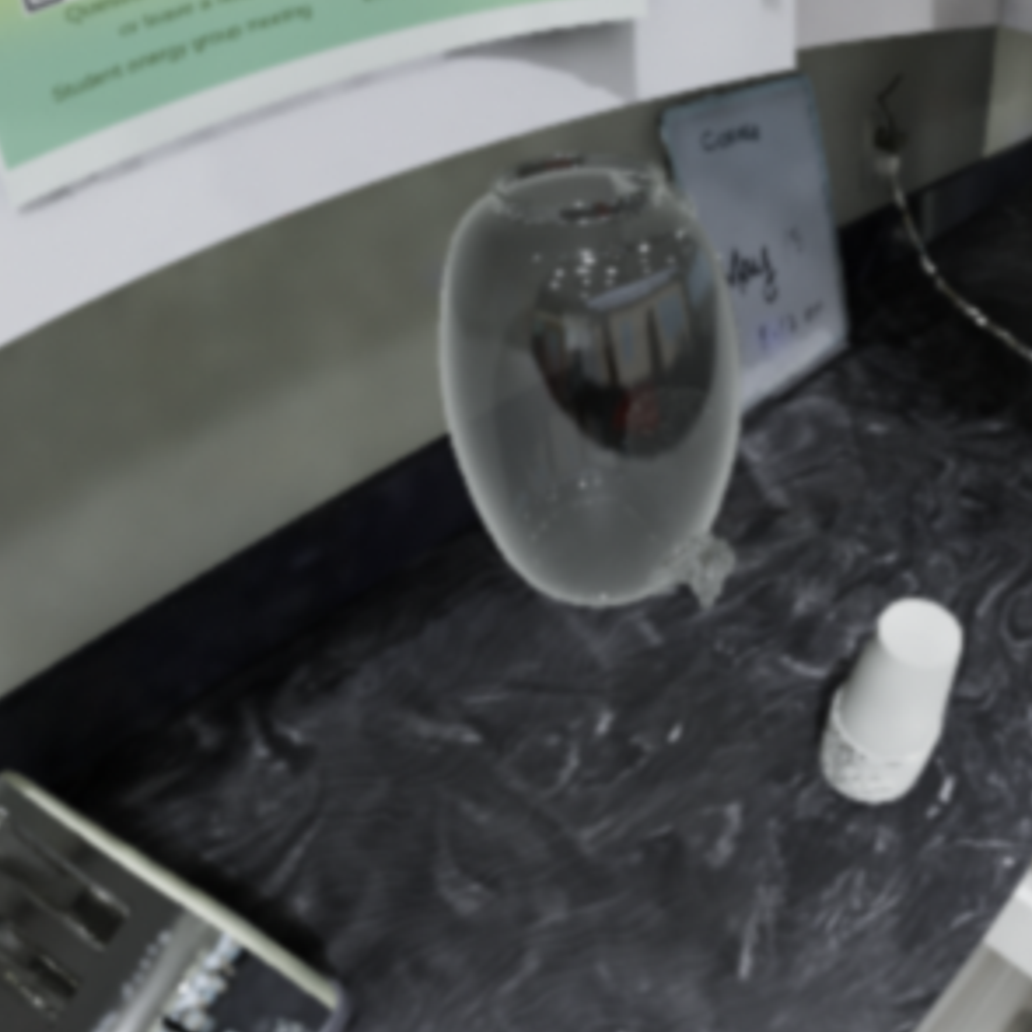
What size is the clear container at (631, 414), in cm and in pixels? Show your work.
Real span ≈ 36.2 cm
Opposite edges: (591, 151), (591, 605)
Span in the image = 605 − 151 = 454 px
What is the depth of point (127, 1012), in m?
0.300
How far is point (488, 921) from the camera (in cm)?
49.2
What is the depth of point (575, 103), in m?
0.263
